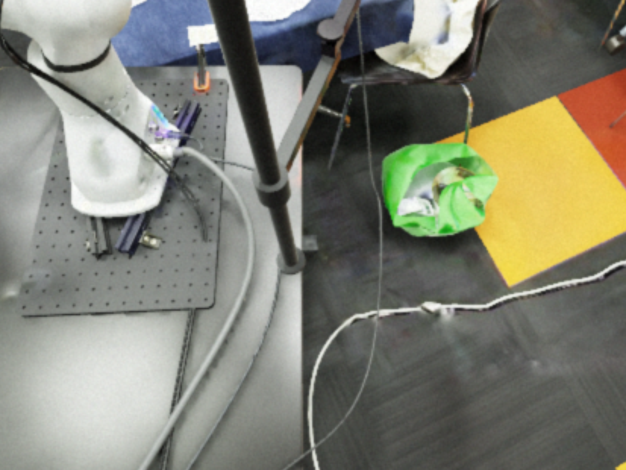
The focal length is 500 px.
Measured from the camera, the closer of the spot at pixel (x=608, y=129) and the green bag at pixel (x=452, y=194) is the green bag at pixel (x=452, y=194).
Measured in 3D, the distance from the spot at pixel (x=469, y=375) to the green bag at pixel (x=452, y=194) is 0.58 m.
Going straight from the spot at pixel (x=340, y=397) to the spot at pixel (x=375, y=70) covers 1.01 m.
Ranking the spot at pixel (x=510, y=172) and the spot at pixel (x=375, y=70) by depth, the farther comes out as the spot at pixel (x=510, y=172).
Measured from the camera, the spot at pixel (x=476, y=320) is 1.64 m away.
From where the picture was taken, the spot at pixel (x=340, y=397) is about 1.58 m away.
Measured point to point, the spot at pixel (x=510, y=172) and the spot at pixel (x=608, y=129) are 0.47 m apart.
